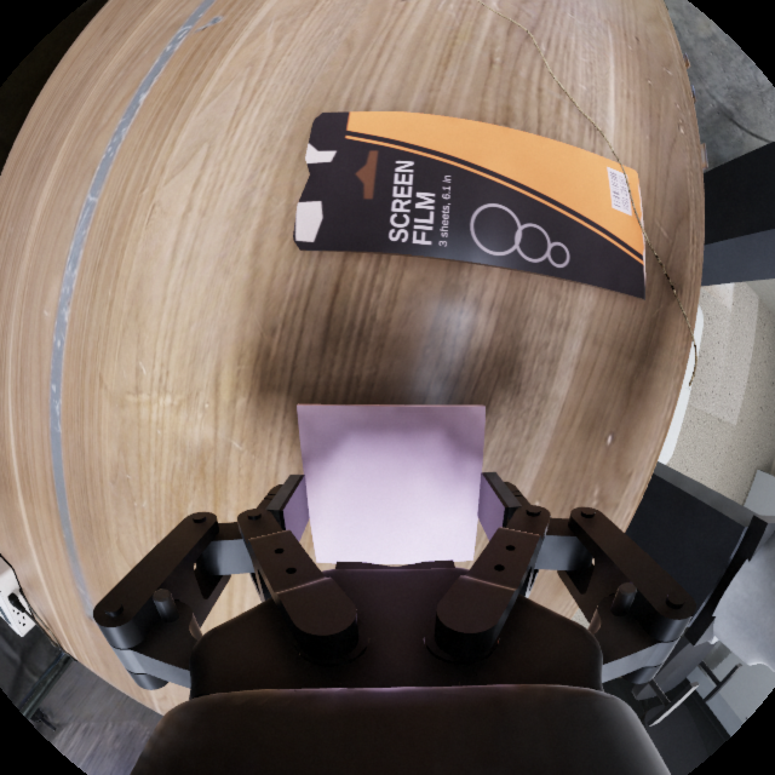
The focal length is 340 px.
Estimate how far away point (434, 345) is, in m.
0.173
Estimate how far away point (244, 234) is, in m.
0.165
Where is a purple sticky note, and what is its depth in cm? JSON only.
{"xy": [406, 482], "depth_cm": 14.0}
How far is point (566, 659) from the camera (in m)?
0.041
